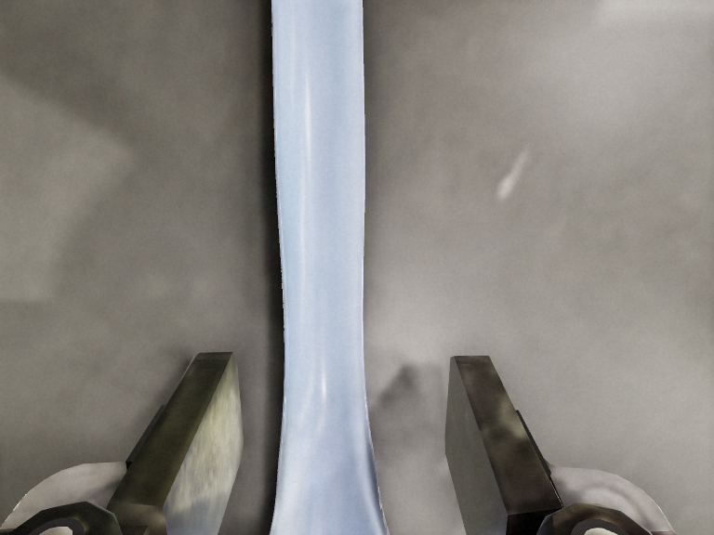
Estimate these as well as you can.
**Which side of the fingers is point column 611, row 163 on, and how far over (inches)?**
Maybe 2.1 inches right.

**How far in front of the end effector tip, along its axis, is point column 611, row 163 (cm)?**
2.0 centimeters along the approach axis.

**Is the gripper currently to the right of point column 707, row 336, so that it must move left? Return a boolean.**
false

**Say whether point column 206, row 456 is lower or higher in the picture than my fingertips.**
Point column 206, row 456 is lower in the picture.

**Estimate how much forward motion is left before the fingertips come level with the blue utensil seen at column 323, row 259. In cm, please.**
About 0.8 centimeters, forward only.

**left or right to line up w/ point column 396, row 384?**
It's right for point column 396, row 384.

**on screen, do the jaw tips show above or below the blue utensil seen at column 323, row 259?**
The jaw tips appear below the blue utensil seen at column 323, row 259 in the photo.

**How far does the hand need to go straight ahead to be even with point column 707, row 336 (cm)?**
Point column 707, row 336 is 1.1 centimeters ahead.

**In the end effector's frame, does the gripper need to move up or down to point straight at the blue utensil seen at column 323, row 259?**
Move the gripper up.

